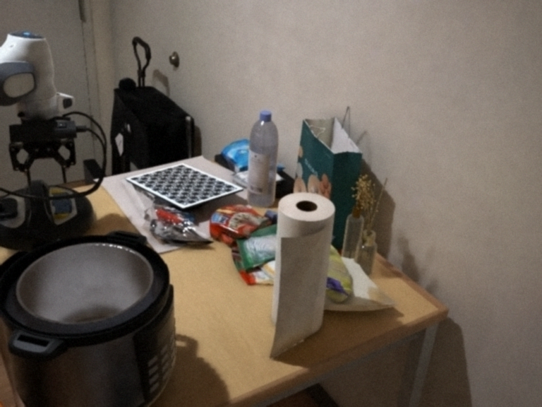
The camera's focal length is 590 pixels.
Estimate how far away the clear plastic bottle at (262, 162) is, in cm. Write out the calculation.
Physical size ≈ 27.4 cm
Edge pixels: (260, 207), (265, 110)
Size in the image = √((265 - 260)² + (207 - 110)²) = 97 px
Distance from the camera = focal length · physical size / size in the image = 590 · 27.4 / 97 = 166.7 cm
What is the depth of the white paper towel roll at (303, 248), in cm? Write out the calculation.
Physical size ≈ 30.2 cm
Edge pixels: (298, 341), (307, 192)
Size in the image = √((307 - 298)² + (341 - 192)²) = 149 px
Distance from the camera = focal length · physical size / size in the image = 590 · 30.2 / 149 = 119.6 cm
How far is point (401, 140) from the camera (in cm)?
138.7
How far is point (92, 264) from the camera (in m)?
1.088
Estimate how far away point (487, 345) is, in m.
1.302
